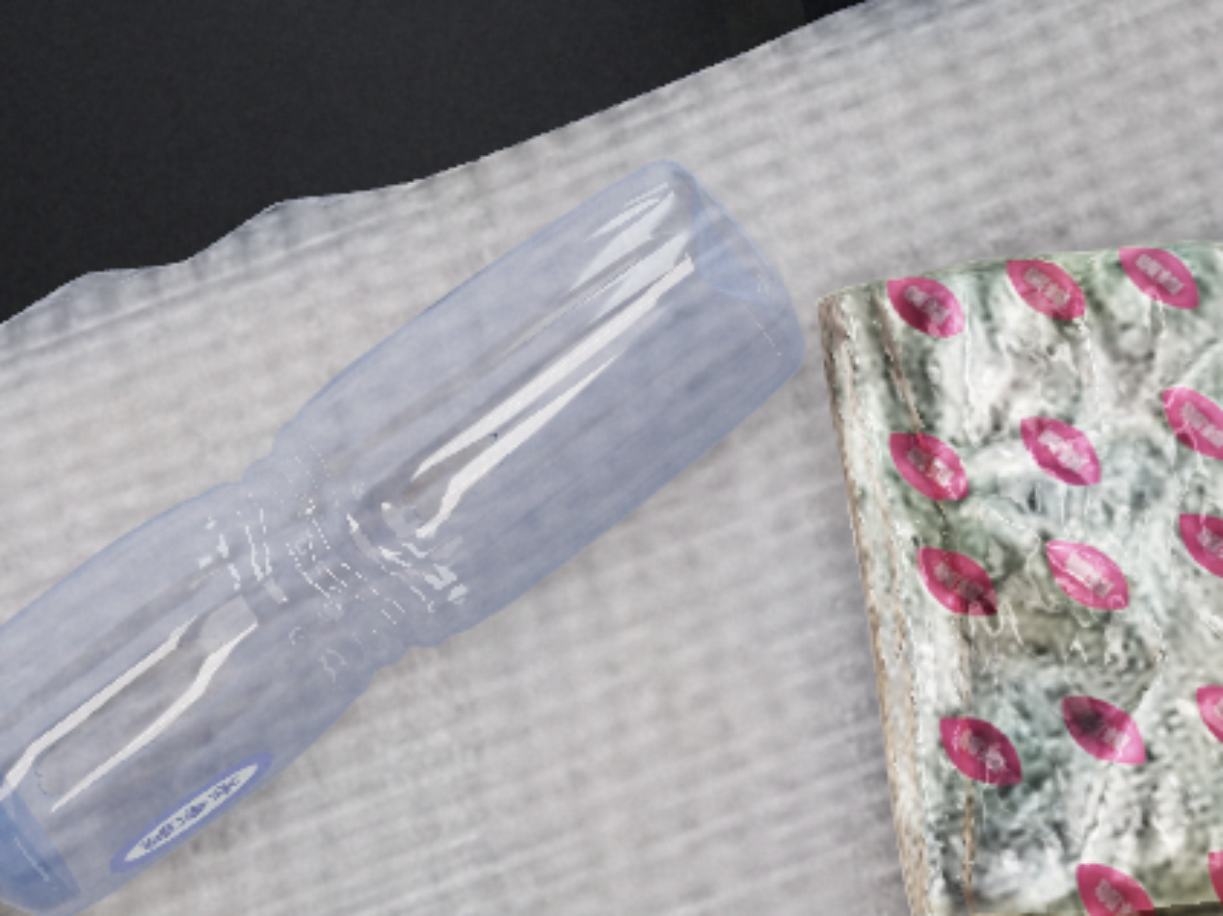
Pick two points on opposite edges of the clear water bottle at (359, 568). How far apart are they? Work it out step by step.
True size ≈ 5.4 cm
Edges: (272, 450), (418, 647)
Size in pixels = √((418 - 272)² + (647 - 450)²) = 245 px
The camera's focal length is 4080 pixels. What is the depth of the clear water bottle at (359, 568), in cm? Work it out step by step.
Depth = focal length × true size / size in pixels = 4080 × 5.4 / 245 = 89.9 cm
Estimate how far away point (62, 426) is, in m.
0.94
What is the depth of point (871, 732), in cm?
90.2
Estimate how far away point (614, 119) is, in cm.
96.0
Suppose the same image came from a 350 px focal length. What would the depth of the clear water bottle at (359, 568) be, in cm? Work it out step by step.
Depth = focal length × true size / size in pixels = 350 × 5.4 / 245 = 7.7 cm
